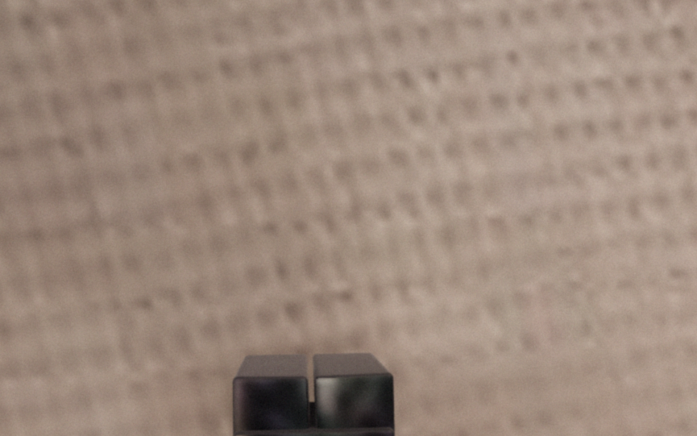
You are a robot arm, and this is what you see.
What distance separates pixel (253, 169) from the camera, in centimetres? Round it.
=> about 19 cm
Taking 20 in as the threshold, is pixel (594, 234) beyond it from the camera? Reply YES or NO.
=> NO
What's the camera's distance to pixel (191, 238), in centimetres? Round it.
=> about 18 cm
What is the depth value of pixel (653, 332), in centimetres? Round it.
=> about 19 cm
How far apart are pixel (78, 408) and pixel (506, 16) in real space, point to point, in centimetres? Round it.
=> about 16 cm
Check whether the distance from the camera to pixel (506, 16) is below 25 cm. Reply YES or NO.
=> YES
